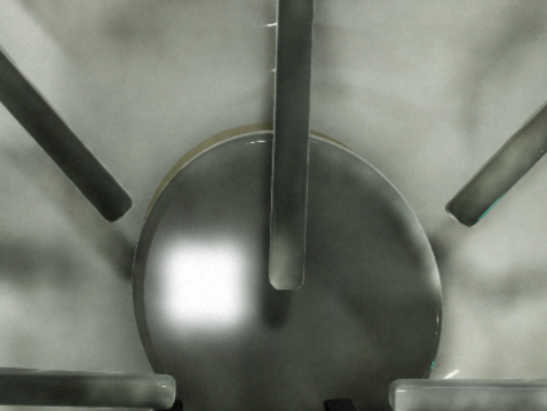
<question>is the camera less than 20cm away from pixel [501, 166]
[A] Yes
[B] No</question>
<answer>[A] Yes</answer>
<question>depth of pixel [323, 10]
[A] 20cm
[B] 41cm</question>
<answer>[A] 20cm</answer>
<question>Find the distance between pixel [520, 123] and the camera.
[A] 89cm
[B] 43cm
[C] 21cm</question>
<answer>[C] 21cm</answer>
